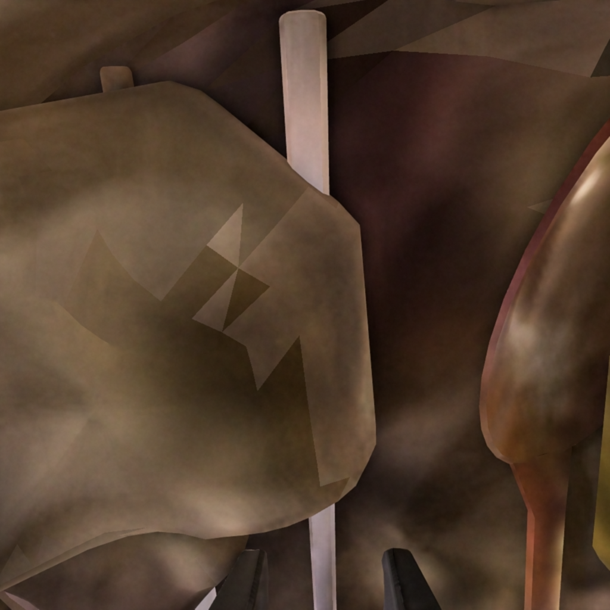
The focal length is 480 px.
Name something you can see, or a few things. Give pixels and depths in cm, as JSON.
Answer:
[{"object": "chopstick", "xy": [310, 43], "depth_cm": 5.9}]

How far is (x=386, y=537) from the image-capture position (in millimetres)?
101

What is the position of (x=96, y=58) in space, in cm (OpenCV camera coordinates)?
(-3.0, -3.5, 6.9)

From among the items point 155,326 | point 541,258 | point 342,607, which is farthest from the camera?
point 342,607

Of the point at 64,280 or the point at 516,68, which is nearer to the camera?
the point at 64,280

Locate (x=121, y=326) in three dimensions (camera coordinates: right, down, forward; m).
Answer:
(-0.016, 0.002, 0.041)

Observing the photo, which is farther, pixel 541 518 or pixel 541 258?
pixel 541 518

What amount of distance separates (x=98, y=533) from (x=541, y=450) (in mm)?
73

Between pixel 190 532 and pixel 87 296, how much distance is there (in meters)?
0.049

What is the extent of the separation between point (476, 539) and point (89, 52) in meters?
0.112

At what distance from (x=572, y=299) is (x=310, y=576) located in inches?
3.14

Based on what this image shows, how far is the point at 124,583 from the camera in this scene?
0.314ft

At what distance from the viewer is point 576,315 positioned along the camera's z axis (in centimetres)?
7.5

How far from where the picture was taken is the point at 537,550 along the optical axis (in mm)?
90

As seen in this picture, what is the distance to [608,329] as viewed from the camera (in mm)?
76

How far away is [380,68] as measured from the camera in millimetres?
65

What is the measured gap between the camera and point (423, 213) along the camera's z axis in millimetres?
72

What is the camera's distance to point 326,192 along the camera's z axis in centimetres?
6.8
